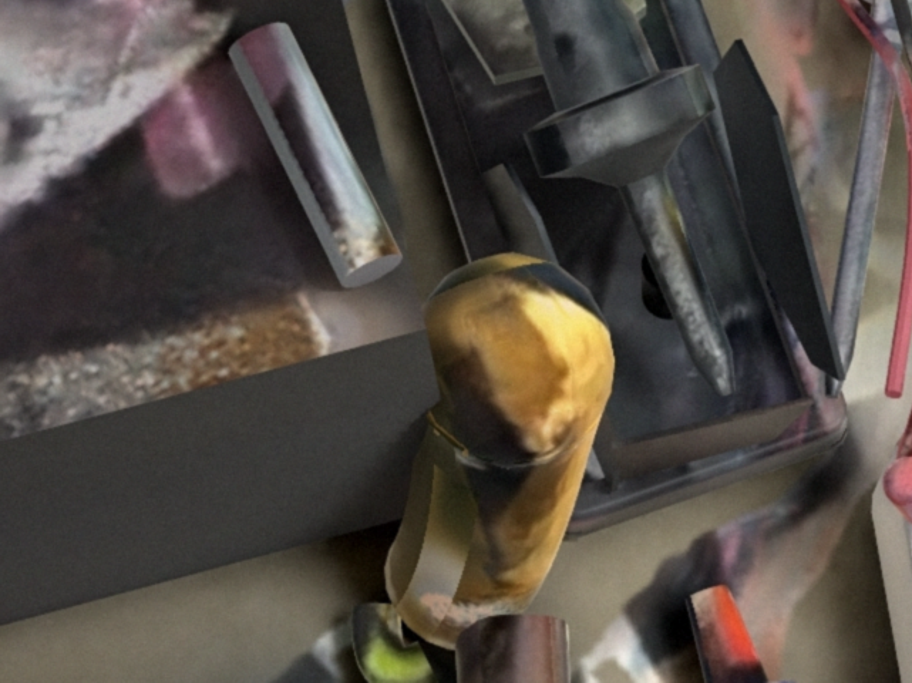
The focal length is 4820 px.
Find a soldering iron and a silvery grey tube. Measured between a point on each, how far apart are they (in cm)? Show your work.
Soldering iron: pixel (601, 93), depth ≈ 102.1 cm
Silvery grey tube: pixel (275, 88), depth ≈ 93.0 cm
Gap across the image ≈ 6.1 cm
Depth gap = 102.1 - 93.0 = 9.1 cm
Distance = sqrt(gap across the image^2 + depth gap^2) = sqrt(6.1^2 + 9.1^2) = 11.0 cm
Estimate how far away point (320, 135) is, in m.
0.93
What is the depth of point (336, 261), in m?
0.92
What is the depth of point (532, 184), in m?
1.08
